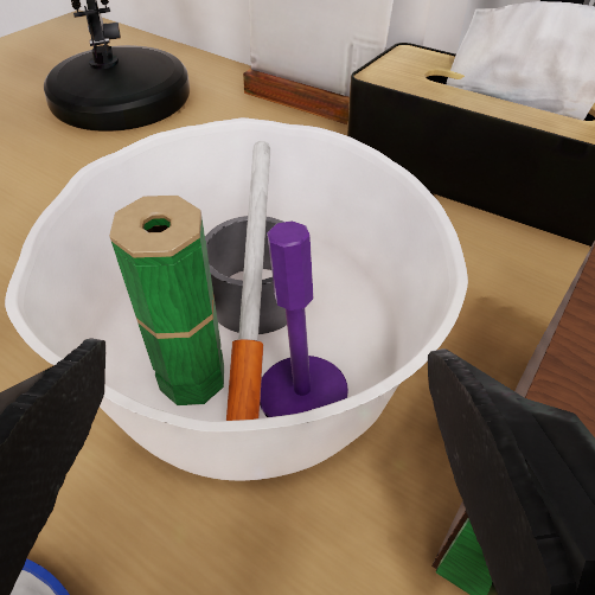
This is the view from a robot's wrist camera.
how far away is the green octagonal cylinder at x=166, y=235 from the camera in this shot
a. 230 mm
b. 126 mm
a.

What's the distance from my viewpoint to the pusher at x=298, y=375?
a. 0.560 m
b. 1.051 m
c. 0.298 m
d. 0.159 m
c.

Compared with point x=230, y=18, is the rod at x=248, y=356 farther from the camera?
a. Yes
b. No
b.

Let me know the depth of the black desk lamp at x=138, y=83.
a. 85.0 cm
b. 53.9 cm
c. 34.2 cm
b.

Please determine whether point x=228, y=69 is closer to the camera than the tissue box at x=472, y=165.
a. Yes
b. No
b.

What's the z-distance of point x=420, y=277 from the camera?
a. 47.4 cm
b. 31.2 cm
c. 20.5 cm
b.

